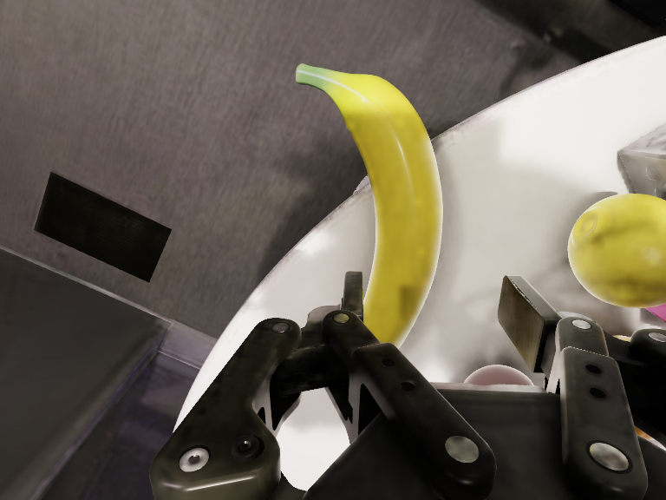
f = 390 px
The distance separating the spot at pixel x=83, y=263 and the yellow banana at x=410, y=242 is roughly 1.563 m.
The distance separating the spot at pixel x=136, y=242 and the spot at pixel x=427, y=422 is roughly 1.499 m.
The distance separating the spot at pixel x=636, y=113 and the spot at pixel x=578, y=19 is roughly 1.195 m.
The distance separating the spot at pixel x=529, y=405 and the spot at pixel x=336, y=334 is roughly 0.051 m.
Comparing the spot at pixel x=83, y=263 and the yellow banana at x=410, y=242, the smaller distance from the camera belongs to the yellow banana at x=410, y=242.
